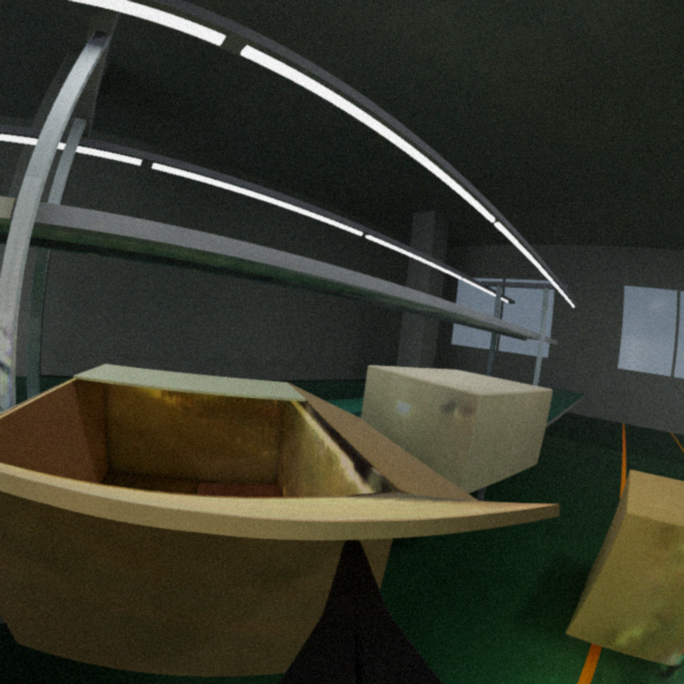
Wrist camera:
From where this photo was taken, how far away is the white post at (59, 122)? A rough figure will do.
Around 39 cm.
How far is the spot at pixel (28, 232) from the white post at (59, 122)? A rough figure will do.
Around 22 cm.
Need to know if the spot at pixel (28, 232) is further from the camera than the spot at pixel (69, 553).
Yes.
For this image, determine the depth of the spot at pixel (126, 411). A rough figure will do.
Around 55 cm.
